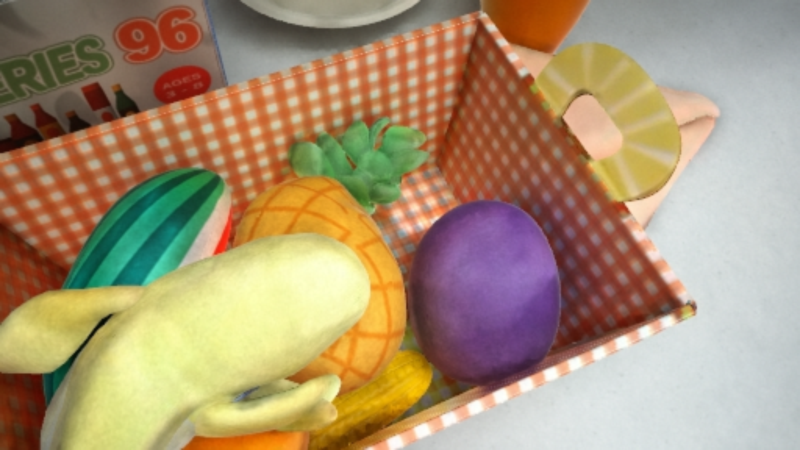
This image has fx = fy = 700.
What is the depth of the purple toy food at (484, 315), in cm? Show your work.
Real size ~ 8.7 cm
Endpoints: (484, 200), (484, 385)
Size in the image = 385 - 200 = 185 px
Distance = focal length * real size / size in the image = 700 * 8.7 / 185 = 32.9 cm
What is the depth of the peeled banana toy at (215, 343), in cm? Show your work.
Real size ~ 11.6 cm
Endpoints: (8, 373), (354, 324)
Size in the image = sqrt((354 - 8)**2 + (373 - 324)**2) = 349 px
Distance = focal length * real size / size in the image = 700 * 11.6 / 349 = 23.3 cm
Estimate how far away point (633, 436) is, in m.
0.355
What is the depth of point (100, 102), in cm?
31.7
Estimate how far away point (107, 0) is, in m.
0.274
